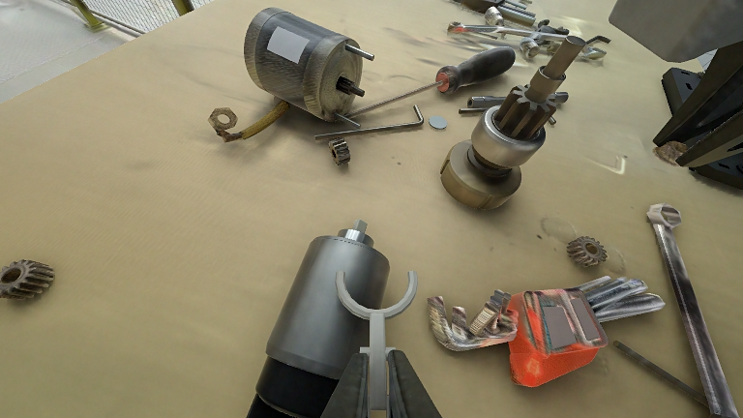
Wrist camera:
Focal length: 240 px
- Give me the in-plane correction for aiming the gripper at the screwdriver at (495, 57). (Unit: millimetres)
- Right 137 millimeters, then up 177 millimeters.
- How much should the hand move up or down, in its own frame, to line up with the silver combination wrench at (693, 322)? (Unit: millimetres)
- Down 35 millimeters.
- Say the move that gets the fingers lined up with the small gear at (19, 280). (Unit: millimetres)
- Left 200 millimeters, then up 2 millimeters.
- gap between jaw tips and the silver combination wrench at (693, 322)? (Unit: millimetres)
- About 219 millimeters.
